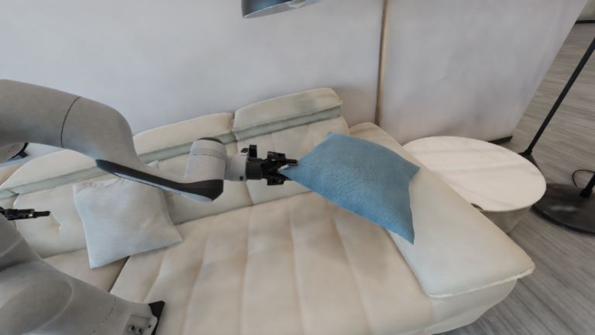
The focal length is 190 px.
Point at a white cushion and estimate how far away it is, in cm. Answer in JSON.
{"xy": [112, 229], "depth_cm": 80.6}
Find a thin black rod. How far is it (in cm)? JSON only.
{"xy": [567, 87], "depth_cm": 98.4}
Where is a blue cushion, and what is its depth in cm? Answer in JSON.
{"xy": [362, 188], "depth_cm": 54.8}
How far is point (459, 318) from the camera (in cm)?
61.6
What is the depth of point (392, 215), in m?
0.512
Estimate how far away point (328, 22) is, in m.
0.933
